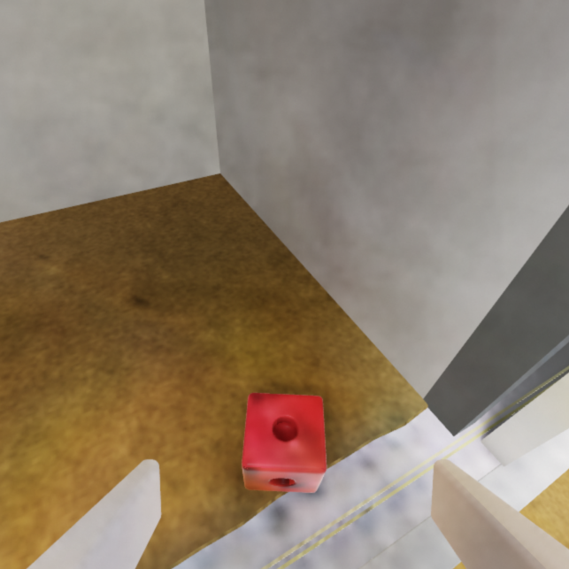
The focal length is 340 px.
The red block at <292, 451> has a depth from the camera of 13.0 cm.
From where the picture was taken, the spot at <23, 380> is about 18.3 cm away.
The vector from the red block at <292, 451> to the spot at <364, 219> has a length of 12.5 cm.
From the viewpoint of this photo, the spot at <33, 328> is 21.0 cm away.
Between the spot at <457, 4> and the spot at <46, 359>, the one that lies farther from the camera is the spot at <46, 359>.
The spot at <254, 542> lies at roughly 13.4 cm from the camera.
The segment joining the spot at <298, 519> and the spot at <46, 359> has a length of 16.9 cm.
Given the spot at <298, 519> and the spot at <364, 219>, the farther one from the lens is the spot at <364, 219>.
